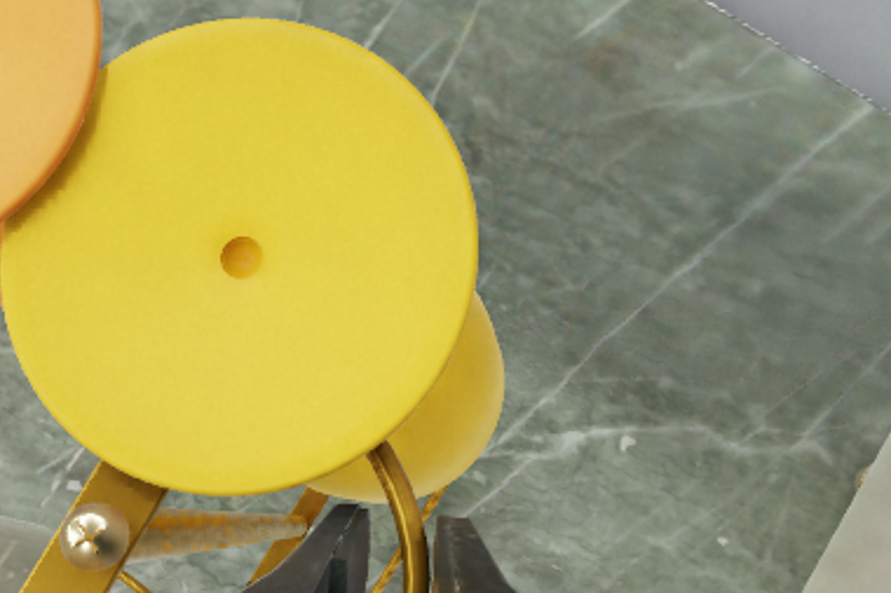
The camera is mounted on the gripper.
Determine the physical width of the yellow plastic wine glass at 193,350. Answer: About 7.5 centimetres, judging by the image.
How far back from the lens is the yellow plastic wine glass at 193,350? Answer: About 13.7 centimetres.
